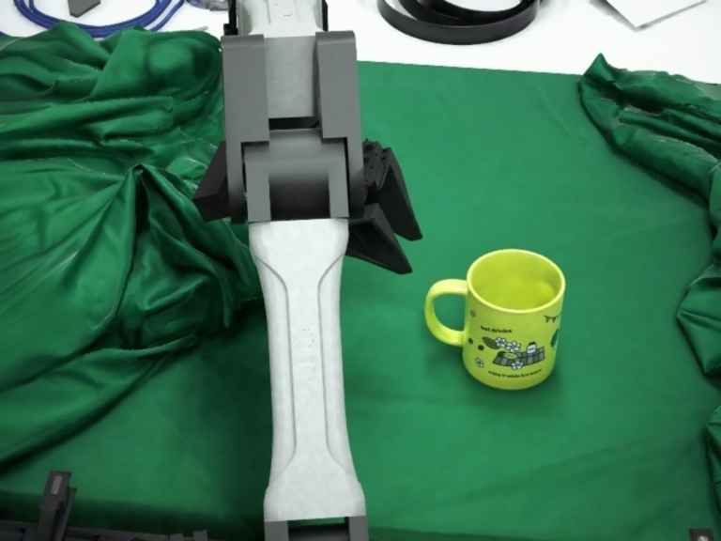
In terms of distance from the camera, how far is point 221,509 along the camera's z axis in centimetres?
129.4

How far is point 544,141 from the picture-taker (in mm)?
1697

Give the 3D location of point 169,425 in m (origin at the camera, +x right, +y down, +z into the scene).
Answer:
(-0.167, 0.135, 1.366)

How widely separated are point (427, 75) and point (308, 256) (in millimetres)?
810

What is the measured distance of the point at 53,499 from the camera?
1218mm

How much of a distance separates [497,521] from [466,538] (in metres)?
0.031

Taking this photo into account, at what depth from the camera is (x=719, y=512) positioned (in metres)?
1.289

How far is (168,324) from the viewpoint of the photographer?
1422mm

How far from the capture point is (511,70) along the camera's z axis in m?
1.805

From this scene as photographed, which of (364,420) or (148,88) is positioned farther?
(148,88)

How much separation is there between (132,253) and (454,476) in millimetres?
347

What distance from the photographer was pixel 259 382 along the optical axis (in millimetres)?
1404

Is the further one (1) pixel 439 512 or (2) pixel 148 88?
(2) pixel 148 88

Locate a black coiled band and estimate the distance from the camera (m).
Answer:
(471, 31), 1.880 m

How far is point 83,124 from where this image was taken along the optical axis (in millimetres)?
1640

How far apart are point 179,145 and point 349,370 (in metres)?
0.356

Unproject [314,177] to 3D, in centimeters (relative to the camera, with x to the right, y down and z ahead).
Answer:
(-3.0, -6.1, 102.8)

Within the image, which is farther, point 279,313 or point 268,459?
point 268,459

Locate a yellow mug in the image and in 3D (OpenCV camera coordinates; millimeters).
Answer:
(524, 337), at (142, 58, 1359)
